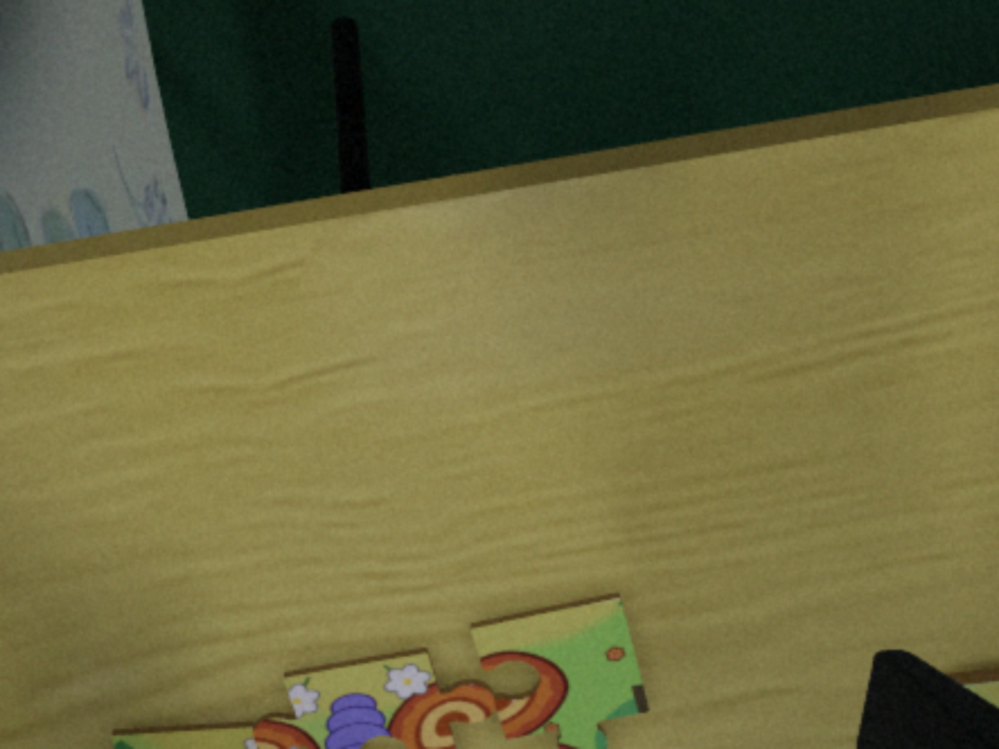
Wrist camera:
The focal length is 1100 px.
- the point at (64, 258) left or right of hand: left
- finger alignment to the point at (542, 711): 35 millimeters to the right, 159 millimeters down
- approach-axis distance from the gripper tips to the point at (542, 711): 158 millimeters
